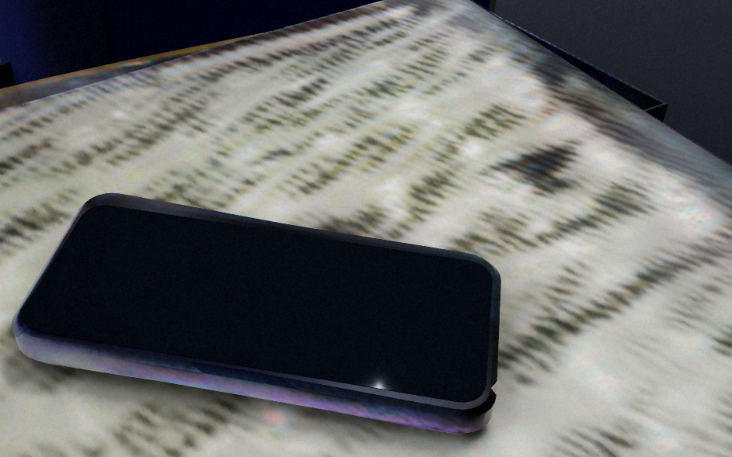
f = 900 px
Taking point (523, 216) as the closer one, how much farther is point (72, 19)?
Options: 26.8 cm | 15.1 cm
26.8 cm
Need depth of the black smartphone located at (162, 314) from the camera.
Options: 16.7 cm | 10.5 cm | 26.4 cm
26.4 cm
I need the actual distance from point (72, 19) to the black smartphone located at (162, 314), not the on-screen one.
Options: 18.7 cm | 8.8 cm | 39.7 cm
39.7 cm
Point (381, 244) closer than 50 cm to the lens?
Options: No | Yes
Yes
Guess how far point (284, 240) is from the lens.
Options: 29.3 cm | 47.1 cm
29.3 cm
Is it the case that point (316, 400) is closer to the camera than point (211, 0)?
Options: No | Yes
Yes
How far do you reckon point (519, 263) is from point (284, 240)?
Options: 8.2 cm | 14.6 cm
8.2 cm
